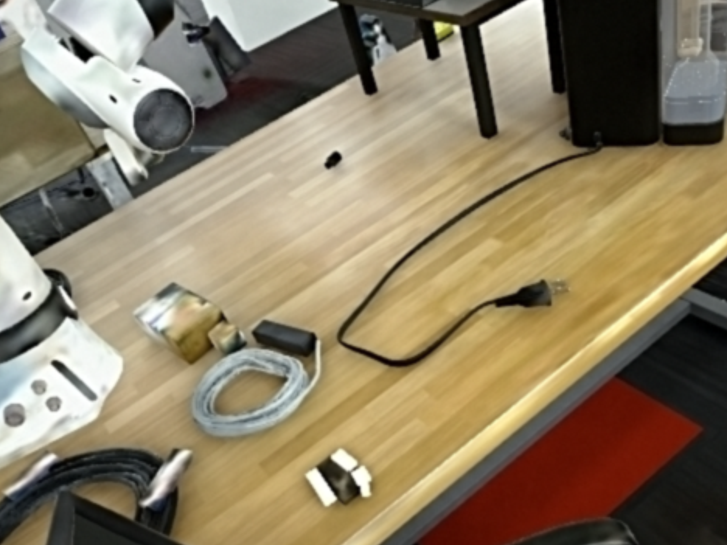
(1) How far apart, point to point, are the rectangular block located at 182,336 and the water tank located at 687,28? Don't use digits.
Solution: Six hundred eighty-nine millimetres.
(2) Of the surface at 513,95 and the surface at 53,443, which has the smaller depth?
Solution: The surface at 53,443.
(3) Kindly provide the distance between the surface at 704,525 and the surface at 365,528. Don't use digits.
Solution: Nine hundred forty-three millimetres.
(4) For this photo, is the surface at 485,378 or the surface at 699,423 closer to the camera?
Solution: The surface at 485,378.
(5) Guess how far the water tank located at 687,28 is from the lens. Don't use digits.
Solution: Eight hundred twelve millimetres.
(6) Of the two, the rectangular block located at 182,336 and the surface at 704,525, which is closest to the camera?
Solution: The rectangular block located at 182,336.
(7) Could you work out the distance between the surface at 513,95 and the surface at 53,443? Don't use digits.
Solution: Eight hundred ninety-three millimetres.
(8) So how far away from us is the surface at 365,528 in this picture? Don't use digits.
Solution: Six hundred eleven millimetres.
